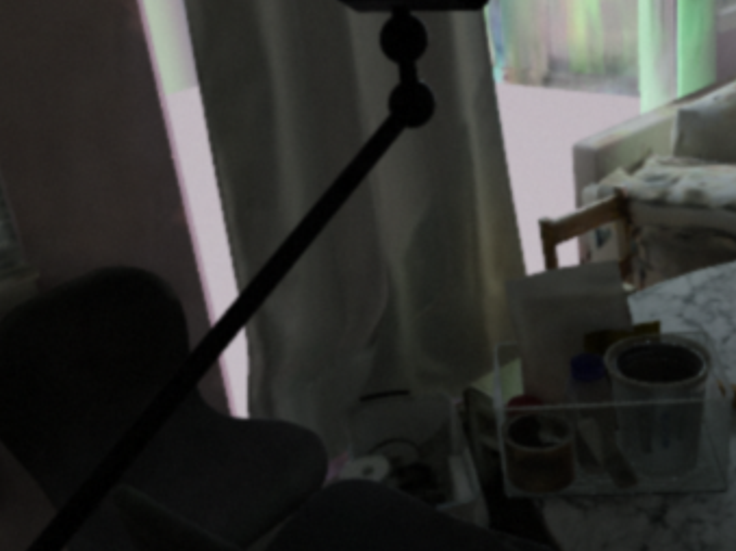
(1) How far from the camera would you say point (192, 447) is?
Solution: Around 1.82 m.
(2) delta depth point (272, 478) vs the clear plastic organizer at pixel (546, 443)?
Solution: Around 0.63 m.
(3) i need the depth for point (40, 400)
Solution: Around 1.71 m.
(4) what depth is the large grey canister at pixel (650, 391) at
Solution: Around 1.00 m.
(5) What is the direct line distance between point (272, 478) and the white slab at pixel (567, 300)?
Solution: Around 0.78 m.
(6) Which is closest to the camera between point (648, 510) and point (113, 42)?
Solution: Point (648, 510).
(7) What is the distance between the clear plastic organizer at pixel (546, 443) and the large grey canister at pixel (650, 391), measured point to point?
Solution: Around 0.13 m.
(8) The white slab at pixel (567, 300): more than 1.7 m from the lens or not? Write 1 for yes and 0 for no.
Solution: 0
